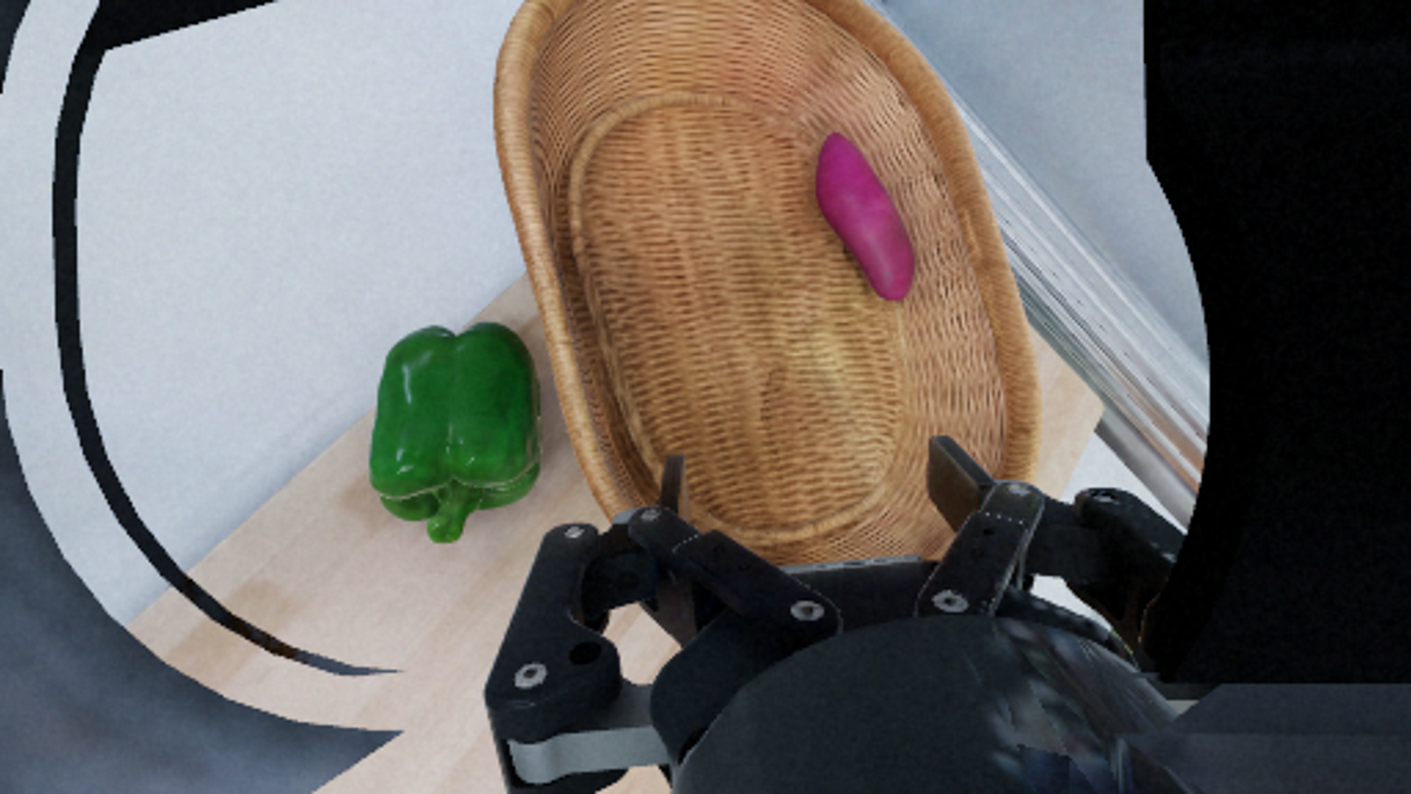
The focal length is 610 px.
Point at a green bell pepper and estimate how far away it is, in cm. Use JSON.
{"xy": [428, 392], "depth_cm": 24.1}
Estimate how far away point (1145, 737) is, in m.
0.01
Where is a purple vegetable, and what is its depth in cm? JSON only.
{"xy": [888, 263], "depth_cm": 36.4}
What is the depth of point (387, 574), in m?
0.27
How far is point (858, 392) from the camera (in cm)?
37.3
